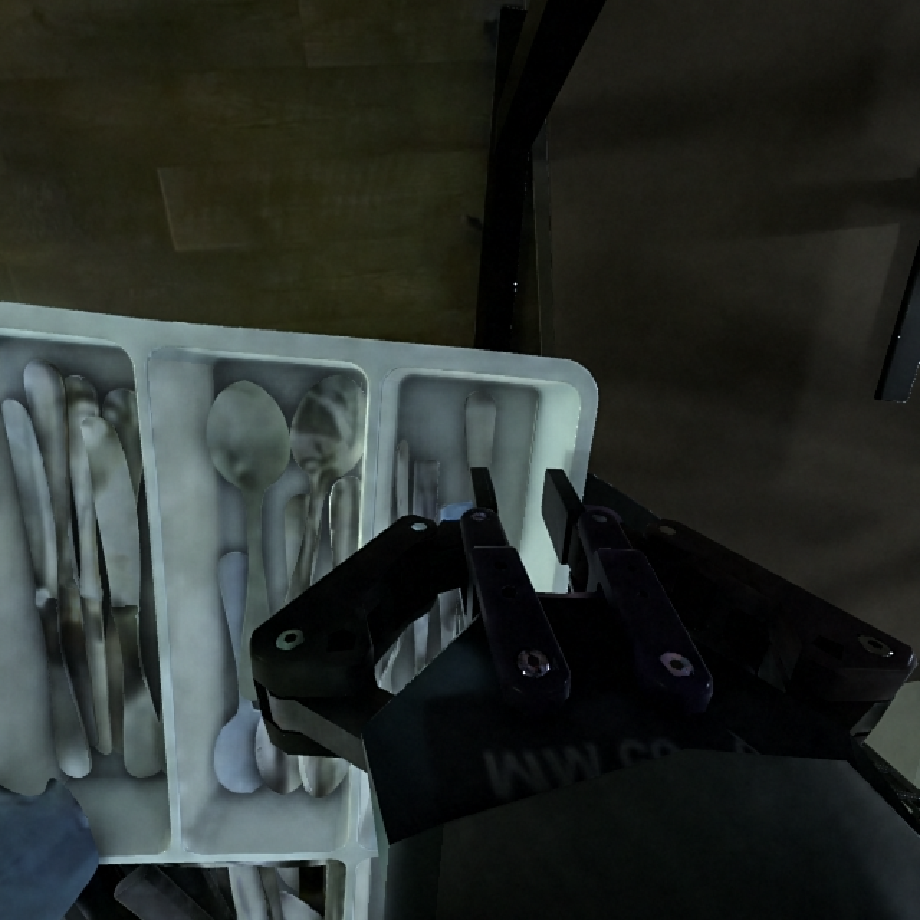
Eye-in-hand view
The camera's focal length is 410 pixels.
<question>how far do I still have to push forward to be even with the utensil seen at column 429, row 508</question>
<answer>About 1.8 inches along the axis.</answer>
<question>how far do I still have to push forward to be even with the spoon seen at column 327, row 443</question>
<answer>About 2.0 inches along the axis.</answer>
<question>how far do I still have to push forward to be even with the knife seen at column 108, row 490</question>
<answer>About 1.3 inches along the axis.</answer>
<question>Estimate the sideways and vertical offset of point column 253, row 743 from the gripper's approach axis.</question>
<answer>The gripper should go 5.9 inches left and 7.1 inches down.</answer>
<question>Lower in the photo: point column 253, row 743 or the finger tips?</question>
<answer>Point column 253, row 743 is lower in the photo.</answer>
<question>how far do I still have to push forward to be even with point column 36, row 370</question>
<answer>About 1.7 inches along the axis.</answer>
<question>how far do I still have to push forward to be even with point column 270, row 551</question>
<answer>About 1.6 inches along the axis.</answer>
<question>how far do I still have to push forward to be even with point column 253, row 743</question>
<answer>About 0.5 inches along the axis.</answer>
